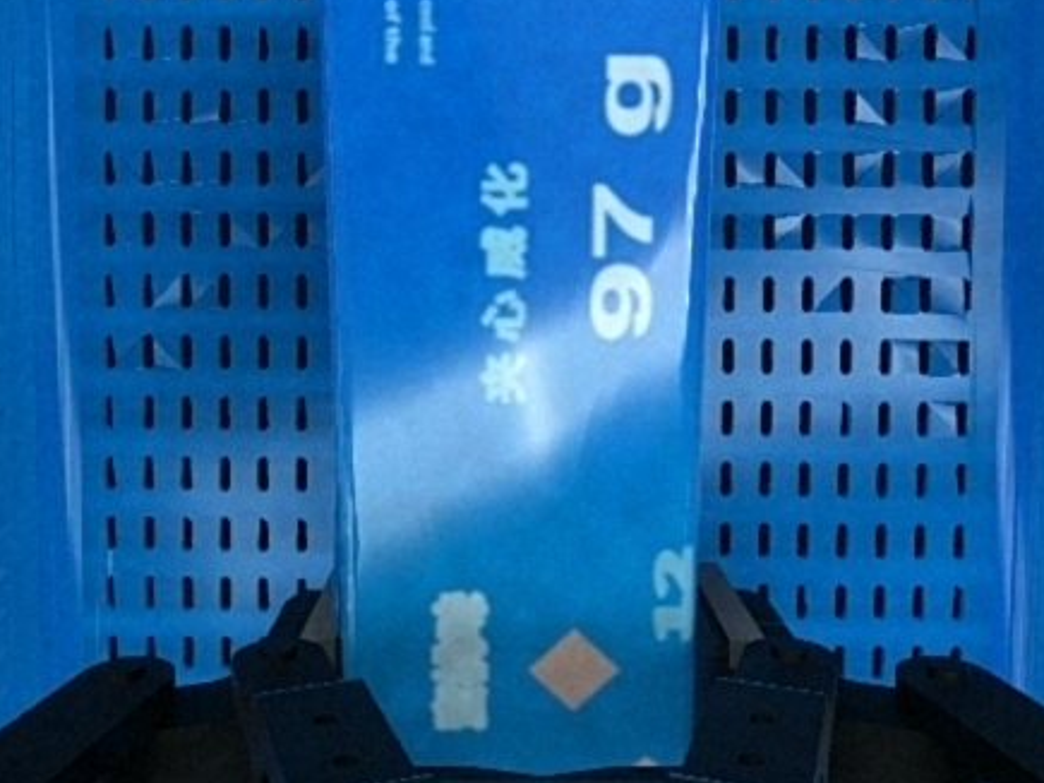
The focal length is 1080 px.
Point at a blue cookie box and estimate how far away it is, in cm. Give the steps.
Position in the image: (584, 241)
Edges: (331, 355), (705, 362)
Span in the image = √((705 − 331)² + (362 − 355)²) = 374 px
True span ≈ 5.0 cm
Depth = focal length × true span / span in the image = 1080 × 5.0 / 374 = 14.4 cm
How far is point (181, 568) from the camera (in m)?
0.214
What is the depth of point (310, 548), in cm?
21.3
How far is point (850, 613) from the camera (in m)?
0.211
